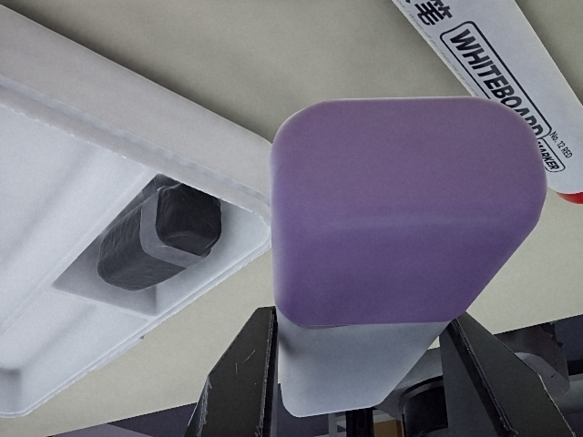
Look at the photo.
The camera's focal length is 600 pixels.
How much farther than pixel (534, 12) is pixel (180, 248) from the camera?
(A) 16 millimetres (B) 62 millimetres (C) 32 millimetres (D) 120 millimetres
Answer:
(C)
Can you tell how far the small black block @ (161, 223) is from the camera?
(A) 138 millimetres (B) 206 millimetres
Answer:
(A)
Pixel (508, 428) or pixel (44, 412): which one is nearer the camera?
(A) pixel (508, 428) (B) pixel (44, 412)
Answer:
(A)
